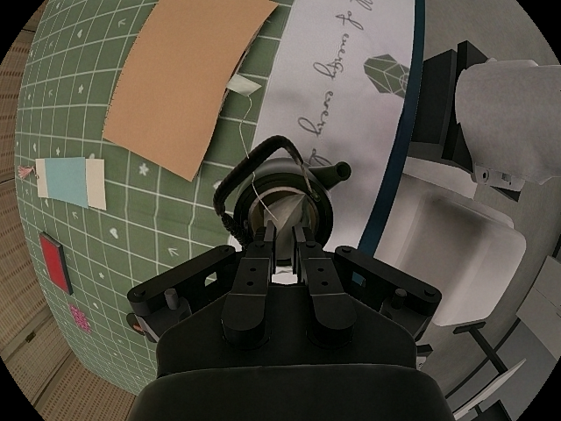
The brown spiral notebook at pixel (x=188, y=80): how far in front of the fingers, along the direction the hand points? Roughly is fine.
7 centimeters

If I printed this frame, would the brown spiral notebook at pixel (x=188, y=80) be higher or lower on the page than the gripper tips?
higher

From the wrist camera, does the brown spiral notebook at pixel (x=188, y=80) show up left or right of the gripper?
left

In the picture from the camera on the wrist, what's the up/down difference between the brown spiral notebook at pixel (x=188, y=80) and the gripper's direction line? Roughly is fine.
up 13 centimeters

